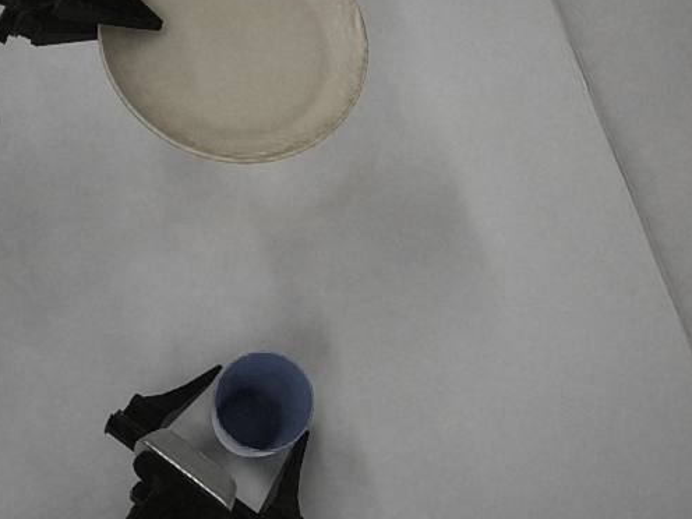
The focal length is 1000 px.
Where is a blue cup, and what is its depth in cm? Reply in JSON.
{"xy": [260, 406], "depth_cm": 86.6}
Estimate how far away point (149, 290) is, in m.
0.88
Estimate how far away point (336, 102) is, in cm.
73.3
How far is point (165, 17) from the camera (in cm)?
72.9
